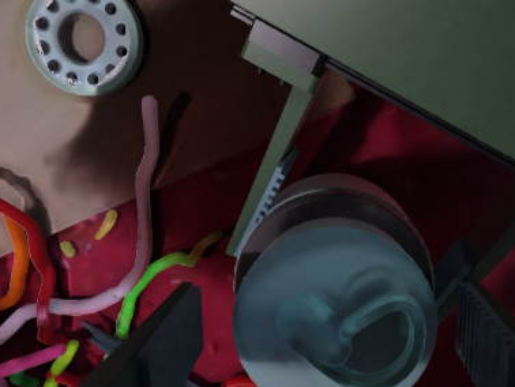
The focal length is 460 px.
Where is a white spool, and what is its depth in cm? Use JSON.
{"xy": [45, 57], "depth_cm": 21.8}
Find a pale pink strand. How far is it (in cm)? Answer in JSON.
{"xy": [151, 156], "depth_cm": 22.3}
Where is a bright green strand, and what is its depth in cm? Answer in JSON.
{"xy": [162, 265], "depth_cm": 24.0}
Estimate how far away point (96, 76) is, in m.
0.226
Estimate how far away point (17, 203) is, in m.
0.237
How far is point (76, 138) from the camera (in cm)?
23.1
